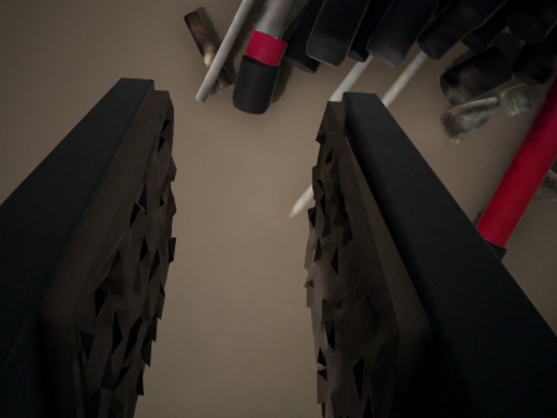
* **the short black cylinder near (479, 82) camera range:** 17.3 centimeters
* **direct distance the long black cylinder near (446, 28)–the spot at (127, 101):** 11.8 centimeters
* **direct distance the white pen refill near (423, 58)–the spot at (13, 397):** 16.0 centimeters
